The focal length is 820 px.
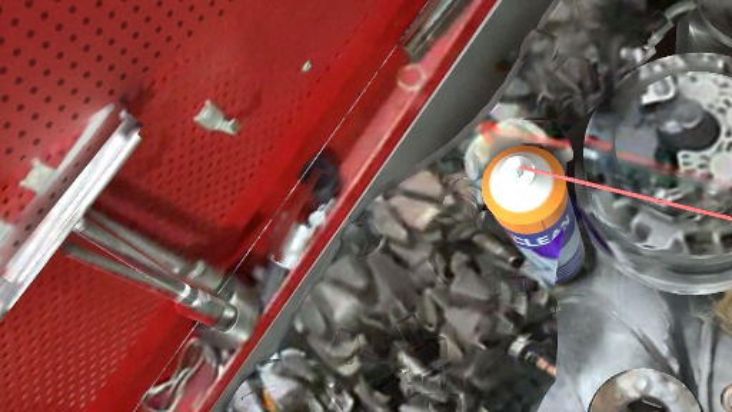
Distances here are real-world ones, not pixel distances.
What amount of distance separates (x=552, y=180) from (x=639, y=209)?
0.213 feet

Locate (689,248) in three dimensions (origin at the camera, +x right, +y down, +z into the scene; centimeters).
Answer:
(21.1, 2.7, 53.4)

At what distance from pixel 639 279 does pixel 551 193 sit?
0.420 feet

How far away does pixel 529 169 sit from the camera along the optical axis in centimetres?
51.4

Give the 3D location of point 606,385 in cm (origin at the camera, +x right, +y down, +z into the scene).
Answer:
(15.8, 11.8, 53.8)

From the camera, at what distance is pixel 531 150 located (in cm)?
55.0

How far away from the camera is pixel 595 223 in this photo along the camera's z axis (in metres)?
0.606

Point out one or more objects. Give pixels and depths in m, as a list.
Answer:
- aerosol can (523, 198): 0.532 m

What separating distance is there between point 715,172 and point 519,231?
0.130 meters

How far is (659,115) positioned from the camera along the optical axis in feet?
1.814

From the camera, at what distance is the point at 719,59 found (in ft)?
1.857

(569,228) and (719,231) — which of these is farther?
(569,228)

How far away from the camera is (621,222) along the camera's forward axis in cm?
55.3

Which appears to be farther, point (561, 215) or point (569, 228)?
point (569, 228)

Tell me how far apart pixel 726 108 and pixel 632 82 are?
6.7 cm

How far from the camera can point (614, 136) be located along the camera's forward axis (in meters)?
0.568

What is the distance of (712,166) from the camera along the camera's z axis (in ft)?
1.744
